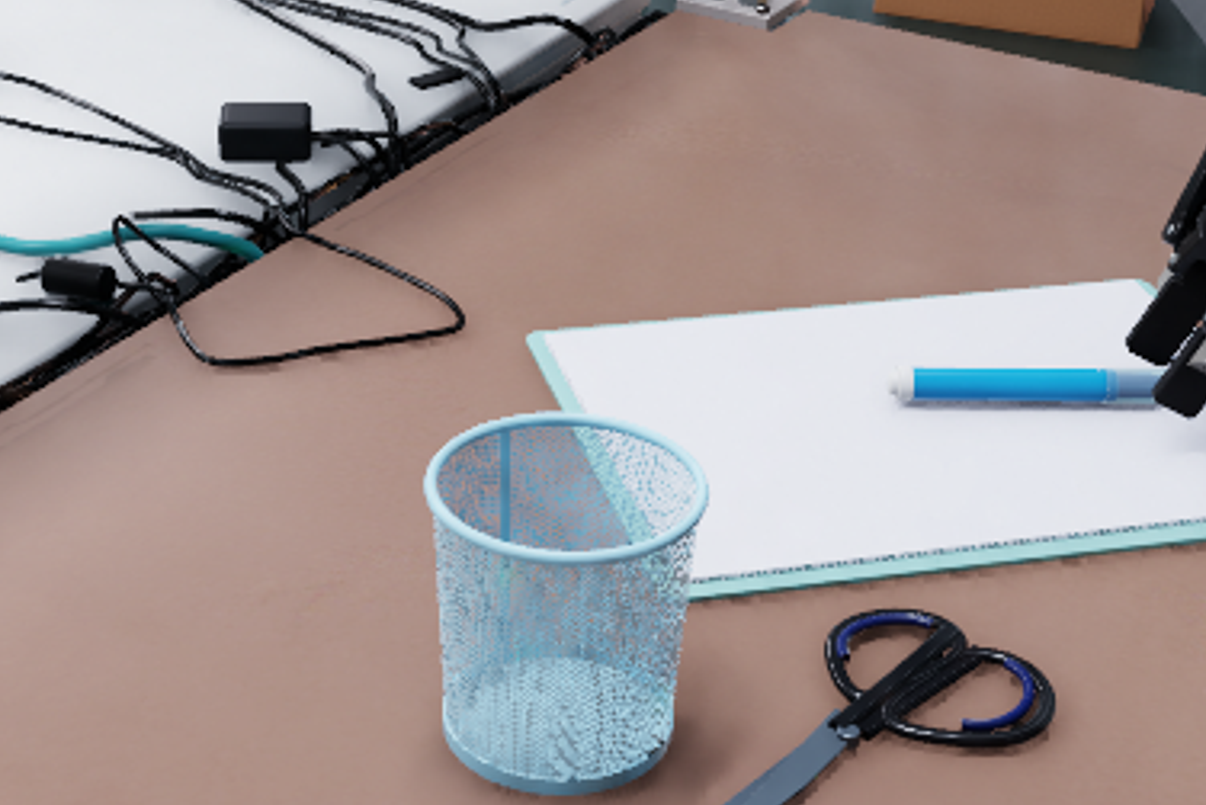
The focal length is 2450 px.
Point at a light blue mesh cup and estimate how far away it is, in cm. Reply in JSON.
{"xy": [527, 739], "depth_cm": 81.5}
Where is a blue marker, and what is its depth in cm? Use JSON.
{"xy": [1076, 380], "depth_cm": 106.6}
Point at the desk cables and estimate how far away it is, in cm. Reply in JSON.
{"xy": [287, 126], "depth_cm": 131.1}
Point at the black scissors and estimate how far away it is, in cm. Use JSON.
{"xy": [957, 662], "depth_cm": 89.6}
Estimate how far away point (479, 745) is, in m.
0.828
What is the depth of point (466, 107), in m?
1.429
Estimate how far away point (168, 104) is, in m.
1.393
